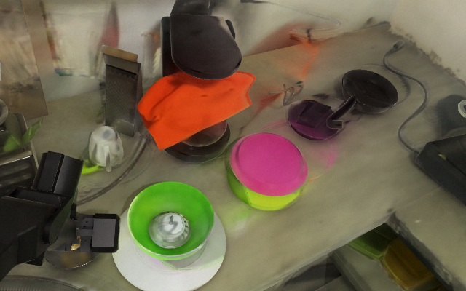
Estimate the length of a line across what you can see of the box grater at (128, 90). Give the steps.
Actual span ≈ 8.1 cm
Edge pixels: (105, 91), (142, 90)
Apparent span = √((142 − 105)² + (91 − 90)²) = 37 px
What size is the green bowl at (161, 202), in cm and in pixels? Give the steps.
Actual span ≈ 15.9 cm
Edge pixels: (127, 221), (213, 221)
Apparent span = 213 − 127 = 86 px
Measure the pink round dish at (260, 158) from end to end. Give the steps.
Actual span ≈ 17.2 cm
Edge pixels: (230, 164), (307, 164)
Apparent span = 307 − 230 = 77 px
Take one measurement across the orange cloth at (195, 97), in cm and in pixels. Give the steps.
Actual span ≈ 25.9 cm
Edge pixels: (143, 123), (248, 72)
Apparent span = √((248 − 143)² + (123 − 72)²) = 117 px
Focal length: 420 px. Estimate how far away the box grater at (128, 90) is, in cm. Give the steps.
Depth = focal length × actual span / apparent span = 420 × 8.1 / 37 = 91.9 cm
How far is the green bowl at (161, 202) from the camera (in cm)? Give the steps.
Depth = focal length × actual span / apparent span = 420 × 15.9 / 86 = 77.7 cm
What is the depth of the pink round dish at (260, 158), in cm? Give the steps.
Depth = focal length × actual span / apparent span = 420 × 17.2 / 77 = 93.8 cm
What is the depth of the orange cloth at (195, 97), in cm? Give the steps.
Depth = focal length × actual span / apparent span = 420 × 25.9 / 117 = 93.0 cm
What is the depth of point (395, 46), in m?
1.424
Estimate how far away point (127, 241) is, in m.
0.792
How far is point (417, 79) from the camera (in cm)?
132.5
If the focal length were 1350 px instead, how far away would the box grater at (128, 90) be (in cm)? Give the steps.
Depth = focal length × actual span / apparent span = 1350 × 8.1 / 37 = 295.5 cm
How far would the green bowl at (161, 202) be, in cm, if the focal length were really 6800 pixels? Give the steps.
Depth = focal length × actual span / apparent span = 6800 × 15.9 / 86 = 1257.2 cm
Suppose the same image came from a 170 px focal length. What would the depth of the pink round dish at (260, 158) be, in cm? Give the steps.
Depth = focal length × actual span / apparent span = 170 × 17.2 / 77 = 38.0 cm
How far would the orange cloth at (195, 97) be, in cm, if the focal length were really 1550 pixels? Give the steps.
Depth = focal length × actual span / apparent span = 1550 × 25.9 / 117 = 343.1 cm
